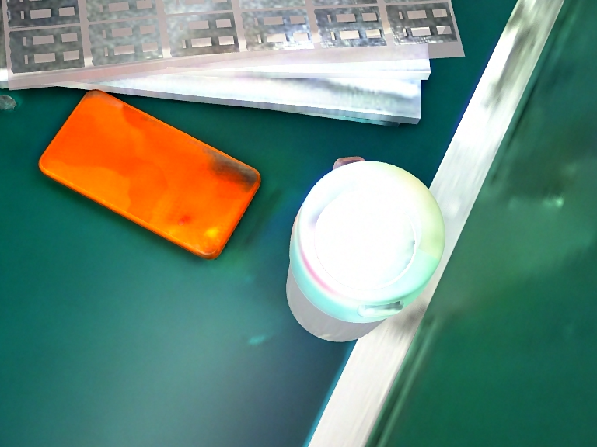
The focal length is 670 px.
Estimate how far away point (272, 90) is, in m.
0.58
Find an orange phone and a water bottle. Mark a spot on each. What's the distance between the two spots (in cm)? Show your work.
Orange phone: pixel (106, 156), depth ≈ 55.9 cm
Water bottle: pixel (350, 273), depth ≈ 36.7 cm
Gap in the image plane ≈ 20.5 cm
Depth gap = 55.9 − 36.7 = 19.2 cm
Total distance = √(gap in the image plane² + depth gap²) = √(20.5² + 19.2²) = 28.1 cm
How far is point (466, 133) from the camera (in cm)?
60.1
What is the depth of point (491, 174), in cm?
59.2
